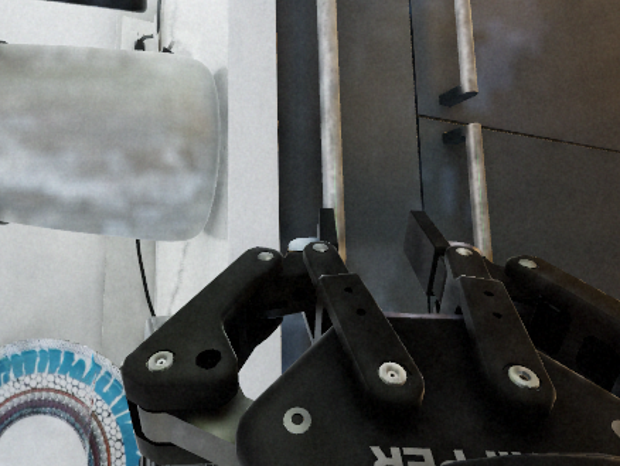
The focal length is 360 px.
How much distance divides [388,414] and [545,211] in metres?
0.453

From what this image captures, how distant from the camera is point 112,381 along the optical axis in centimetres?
63.9

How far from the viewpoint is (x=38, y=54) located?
0.708 feet

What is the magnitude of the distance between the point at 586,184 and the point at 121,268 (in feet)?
2.742

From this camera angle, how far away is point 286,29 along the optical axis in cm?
28.6

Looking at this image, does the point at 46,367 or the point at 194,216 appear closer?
the point at 194,216

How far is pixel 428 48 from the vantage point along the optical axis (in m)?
0.359

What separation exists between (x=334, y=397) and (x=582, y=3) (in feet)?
2.272

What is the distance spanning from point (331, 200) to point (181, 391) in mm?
197

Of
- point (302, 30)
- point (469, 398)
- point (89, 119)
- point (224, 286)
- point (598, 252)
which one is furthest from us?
point (598, 252)

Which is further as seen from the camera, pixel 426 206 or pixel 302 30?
pixel 426 206

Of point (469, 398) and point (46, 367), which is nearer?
point (469, 398)

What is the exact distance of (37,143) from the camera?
20.6cm

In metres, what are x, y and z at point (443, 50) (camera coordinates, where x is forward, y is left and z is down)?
(0.369, -0.142, -0.196)

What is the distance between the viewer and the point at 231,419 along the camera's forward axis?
7.6 centimetres

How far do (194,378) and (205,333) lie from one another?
0.012 meters

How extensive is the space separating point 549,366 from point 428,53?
356 mm

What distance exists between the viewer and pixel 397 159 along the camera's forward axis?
13.07 inches

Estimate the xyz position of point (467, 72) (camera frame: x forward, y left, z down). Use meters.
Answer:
(0.332, -0.150, -0.153)

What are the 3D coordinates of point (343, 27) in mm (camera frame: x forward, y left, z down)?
(312, -30, -188)

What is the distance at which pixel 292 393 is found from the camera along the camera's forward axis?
75mm

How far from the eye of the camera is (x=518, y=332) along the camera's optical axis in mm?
84

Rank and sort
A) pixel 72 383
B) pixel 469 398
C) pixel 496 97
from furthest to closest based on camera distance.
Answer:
pixel 72 383, pixel 496 97, pixel 469 398
